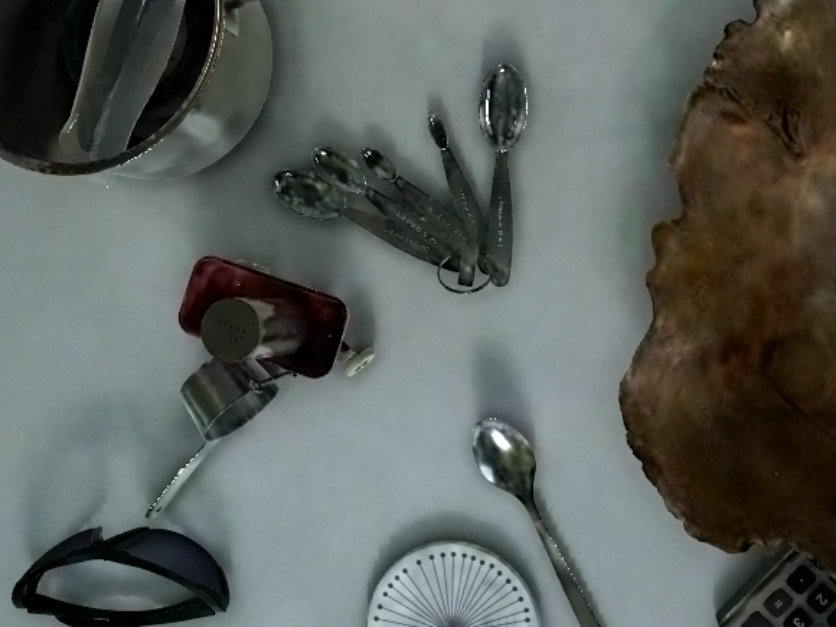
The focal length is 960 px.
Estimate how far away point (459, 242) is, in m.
0.575
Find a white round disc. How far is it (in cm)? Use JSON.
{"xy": [450, 611], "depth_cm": 55.7}
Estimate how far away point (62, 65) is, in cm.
62.7
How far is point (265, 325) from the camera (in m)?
0.493
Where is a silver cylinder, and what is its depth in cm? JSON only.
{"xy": [252, 335], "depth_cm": 48.6}
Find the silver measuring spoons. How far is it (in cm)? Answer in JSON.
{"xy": [404, 225], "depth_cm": 58.0}
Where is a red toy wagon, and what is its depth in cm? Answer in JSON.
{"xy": [198, 299], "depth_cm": 57.2}
